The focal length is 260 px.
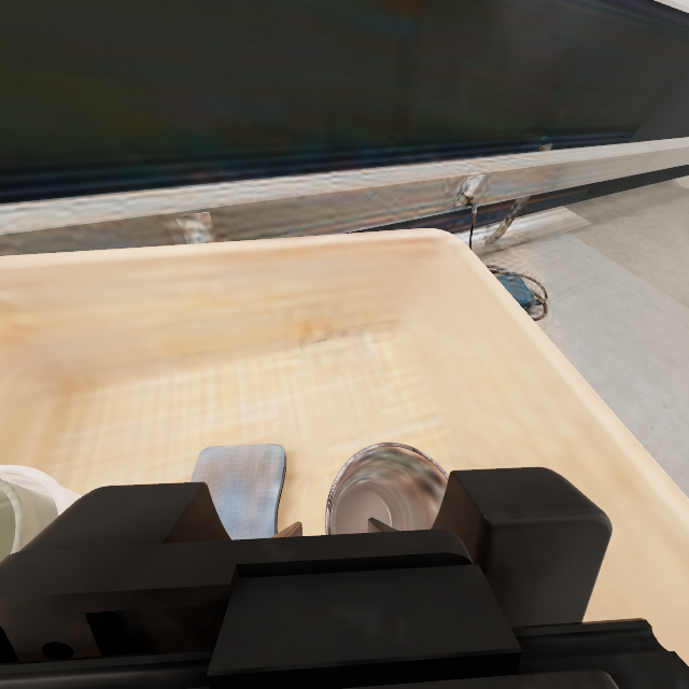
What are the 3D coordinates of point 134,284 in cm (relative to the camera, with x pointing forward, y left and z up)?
(19.4, 15.8, 4.5)

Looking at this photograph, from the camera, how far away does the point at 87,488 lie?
201 mm

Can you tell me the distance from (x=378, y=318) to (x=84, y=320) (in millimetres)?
266

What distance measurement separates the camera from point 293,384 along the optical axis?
0.272 m

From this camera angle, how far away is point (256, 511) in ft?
0.609

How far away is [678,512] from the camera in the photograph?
12.6 centimetres

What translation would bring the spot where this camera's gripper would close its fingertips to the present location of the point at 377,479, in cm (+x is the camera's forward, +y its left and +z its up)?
(6.7, -3.0, -1.0)

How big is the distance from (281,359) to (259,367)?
0.080 feet

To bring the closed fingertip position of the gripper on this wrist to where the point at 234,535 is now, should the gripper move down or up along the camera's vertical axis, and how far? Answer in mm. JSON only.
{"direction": "down", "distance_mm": 35}

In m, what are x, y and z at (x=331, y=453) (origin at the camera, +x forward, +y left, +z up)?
(0.238, 0.012, -0.100)

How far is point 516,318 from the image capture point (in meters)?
0.194

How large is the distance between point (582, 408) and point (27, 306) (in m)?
0.376

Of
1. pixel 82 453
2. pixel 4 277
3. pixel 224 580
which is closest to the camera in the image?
pixel 224 580

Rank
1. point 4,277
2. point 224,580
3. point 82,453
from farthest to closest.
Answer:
point 82,453 > point 4,277 > point 224,580

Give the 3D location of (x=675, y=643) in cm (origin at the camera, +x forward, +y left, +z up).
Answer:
(11.5, -14.7, -13.3)

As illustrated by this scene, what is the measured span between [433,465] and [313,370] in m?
0.164

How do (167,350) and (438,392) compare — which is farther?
(438,392)

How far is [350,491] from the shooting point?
21.6 cm

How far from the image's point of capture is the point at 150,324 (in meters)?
0.221

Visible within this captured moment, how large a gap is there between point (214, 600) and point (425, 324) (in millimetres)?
286

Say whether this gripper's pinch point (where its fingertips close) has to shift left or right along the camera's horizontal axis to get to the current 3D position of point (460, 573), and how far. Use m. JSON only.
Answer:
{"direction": "right", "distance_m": 0.018}

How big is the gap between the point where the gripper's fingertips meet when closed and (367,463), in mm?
45

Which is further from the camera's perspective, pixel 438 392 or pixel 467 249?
pixel 438 392

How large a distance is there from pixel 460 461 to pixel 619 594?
0.114 m

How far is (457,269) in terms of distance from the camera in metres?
0.241

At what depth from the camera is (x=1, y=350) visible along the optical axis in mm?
192

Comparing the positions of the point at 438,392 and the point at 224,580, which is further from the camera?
the point at 438,392
